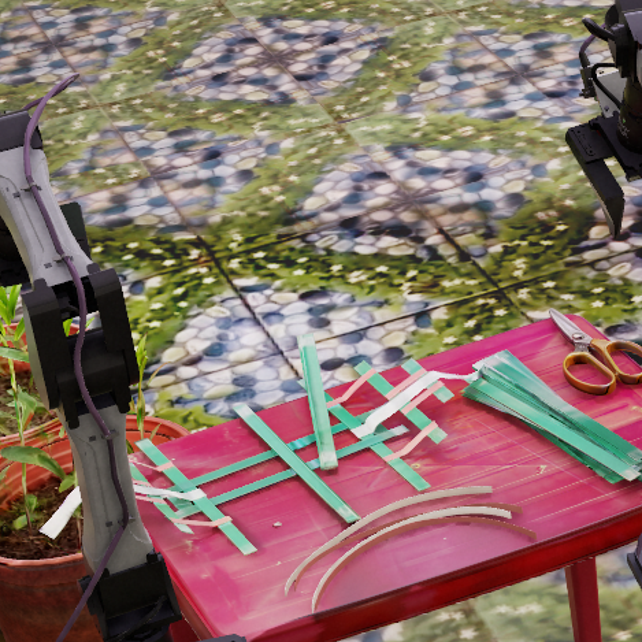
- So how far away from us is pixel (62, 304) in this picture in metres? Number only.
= 2.18
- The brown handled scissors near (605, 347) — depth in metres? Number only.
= 2.87
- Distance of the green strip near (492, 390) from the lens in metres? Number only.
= 2.82
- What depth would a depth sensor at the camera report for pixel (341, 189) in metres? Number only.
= 4.54
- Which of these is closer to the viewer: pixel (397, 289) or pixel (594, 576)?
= pixel (594, 576)
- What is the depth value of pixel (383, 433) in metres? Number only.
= 2.79
